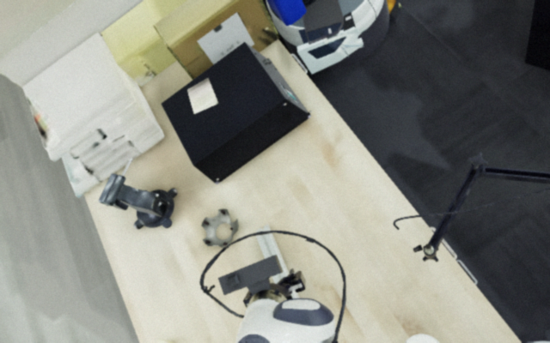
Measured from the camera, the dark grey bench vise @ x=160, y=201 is 1.46 metres away.
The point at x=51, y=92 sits 1.69 metres from the camera.
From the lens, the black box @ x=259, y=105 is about 1.38 metres away.
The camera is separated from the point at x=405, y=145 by 2.30 metres.
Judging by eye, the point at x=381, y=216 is 1.30 metres from the camera.
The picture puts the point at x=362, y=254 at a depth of 1.28 metres.
